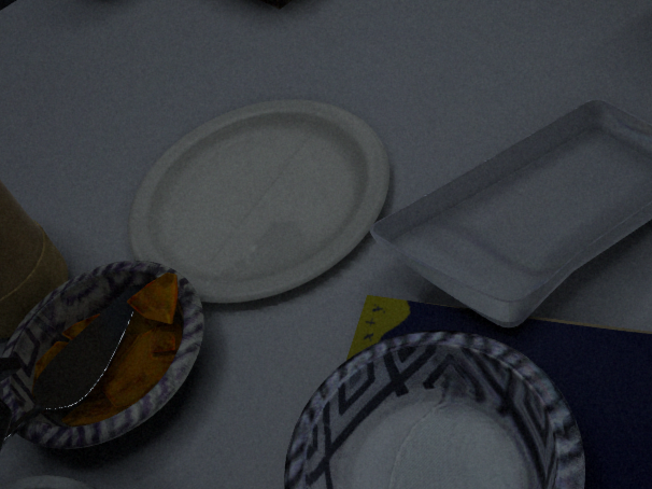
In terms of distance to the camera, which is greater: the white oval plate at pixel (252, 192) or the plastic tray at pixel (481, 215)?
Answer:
The white oval plate
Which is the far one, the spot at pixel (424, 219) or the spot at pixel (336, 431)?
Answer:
The spot at pixel (424, 219)
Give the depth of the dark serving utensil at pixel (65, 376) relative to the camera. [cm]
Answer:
About 55.6 centimetres
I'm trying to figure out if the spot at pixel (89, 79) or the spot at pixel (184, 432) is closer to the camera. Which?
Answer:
The spot at pixel (184, 432)
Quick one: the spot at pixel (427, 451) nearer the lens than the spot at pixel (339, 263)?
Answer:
Yep
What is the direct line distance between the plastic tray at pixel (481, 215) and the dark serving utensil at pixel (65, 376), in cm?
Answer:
About 31.1 centimetres
